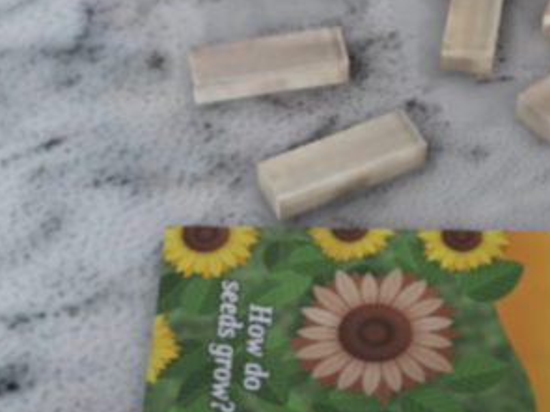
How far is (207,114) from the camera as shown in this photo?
2.483ft

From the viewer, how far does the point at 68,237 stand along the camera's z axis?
0.713 metres

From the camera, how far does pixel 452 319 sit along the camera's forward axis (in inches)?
26.24

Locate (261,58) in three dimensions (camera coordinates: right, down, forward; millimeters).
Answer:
(-6, -71, 757)

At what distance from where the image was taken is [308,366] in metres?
0.653

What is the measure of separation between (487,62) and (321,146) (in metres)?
0.099

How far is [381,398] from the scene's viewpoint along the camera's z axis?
0.639 m

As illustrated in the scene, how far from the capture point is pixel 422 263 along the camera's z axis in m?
0.687

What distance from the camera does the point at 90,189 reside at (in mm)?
730

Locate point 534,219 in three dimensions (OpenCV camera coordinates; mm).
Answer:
(118, 6, 710)

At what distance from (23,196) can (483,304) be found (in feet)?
0.716

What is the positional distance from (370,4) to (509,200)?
14.3 cm

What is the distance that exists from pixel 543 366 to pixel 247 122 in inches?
7.66

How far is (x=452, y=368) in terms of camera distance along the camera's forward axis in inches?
25.55

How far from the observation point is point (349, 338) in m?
0.662

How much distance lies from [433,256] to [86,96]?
7.64 inches

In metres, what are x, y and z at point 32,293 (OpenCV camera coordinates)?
(-0.106, 0.038, 0.695)

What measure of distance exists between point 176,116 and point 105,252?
0.085 m
